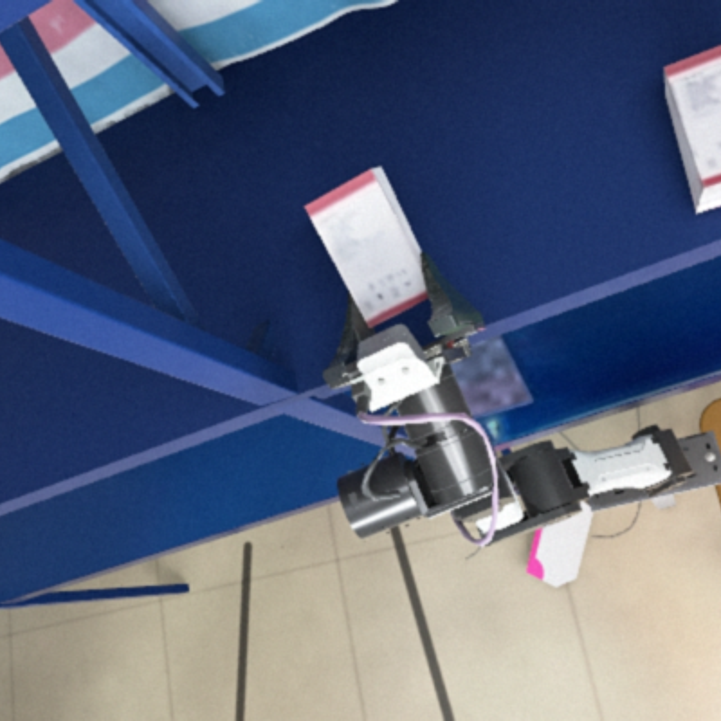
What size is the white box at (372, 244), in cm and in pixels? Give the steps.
Real size ≈ 12.2 cm
Edge pixels: (342, 185), (406, 309)
Size in pixels = √((406 - 342)² + (309 - 185)²) = 140 px
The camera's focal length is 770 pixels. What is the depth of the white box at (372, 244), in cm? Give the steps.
Distance = focal length · real size / size in pixels = 770 · 12.2 / 140 = 67.1 cm
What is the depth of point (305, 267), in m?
0.819
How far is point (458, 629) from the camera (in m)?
1.981
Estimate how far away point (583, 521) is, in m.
1.911
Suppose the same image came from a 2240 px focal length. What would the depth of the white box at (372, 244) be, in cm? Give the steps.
Distance = focal length · real size / size in pixels = 2240 · 12.2 / 140 = 195.2 cm
